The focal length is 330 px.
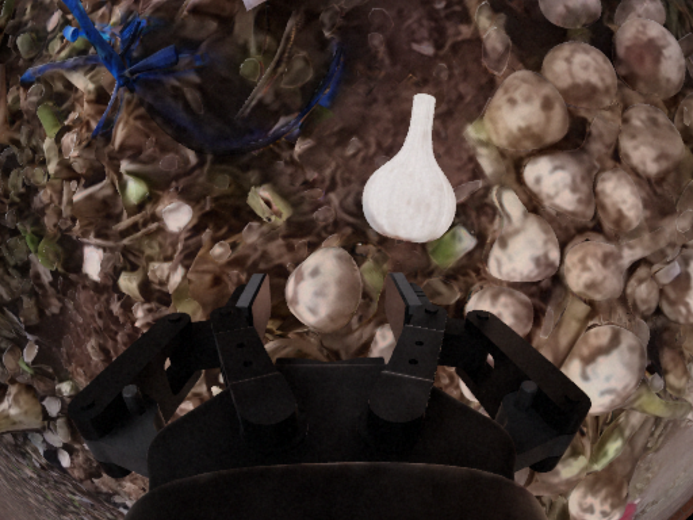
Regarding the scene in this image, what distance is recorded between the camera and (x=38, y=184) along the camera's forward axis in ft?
0.520

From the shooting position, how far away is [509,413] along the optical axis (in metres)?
0.075

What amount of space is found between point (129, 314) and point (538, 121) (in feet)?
0.926

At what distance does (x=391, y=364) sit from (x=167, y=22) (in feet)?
0.643

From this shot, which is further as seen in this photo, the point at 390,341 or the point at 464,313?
the point at 464,313

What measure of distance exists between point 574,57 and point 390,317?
0.170 meters

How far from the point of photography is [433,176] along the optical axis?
0.486 feet

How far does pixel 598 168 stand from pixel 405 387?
0.182 metres

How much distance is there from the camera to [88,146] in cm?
14.3

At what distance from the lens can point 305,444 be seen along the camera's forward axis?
0.198ft

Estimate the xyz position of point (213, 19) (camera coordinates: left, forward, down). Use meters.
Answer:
(0.073, 0.141, -0.136)

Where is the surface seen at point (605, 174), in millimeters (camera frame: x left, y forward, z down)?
(-156, 152, -51)

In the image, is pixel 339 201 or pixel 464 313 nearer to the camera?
pixel 339 201

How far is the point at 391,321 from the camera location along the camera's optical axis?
0.147 m

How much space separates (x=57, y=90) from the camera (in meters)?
0.135

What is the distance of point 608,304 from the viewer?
0.144 meters

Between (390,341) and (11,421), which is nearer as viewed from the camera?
(390,341)
